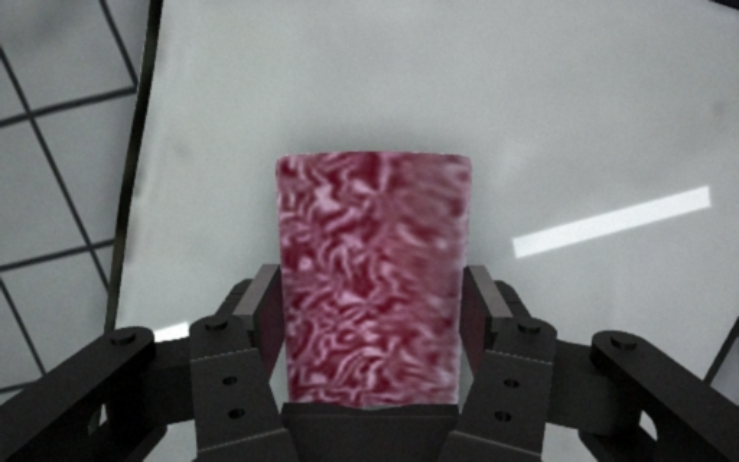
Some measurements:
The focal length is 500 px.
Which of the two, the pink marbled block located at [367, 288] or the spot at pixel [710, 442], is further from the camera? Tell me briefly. The pink marbled block located at [367, 288], I'd say.
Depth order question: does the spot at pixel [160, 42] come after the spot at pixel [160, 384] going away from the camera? yes
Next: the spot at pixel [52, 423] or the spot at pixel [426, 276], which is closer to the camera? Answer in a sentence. The spot at pixel [52, 423] sits closer.
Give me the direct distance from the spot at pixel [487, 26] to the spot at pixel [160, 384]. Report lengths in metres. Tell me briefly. Straight line: 0.133 m.
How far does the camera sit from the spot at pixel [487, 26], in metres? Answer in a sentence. It's 0.153 m away.
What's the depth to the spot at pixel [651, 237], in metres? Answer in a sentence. That's 0.173 m.
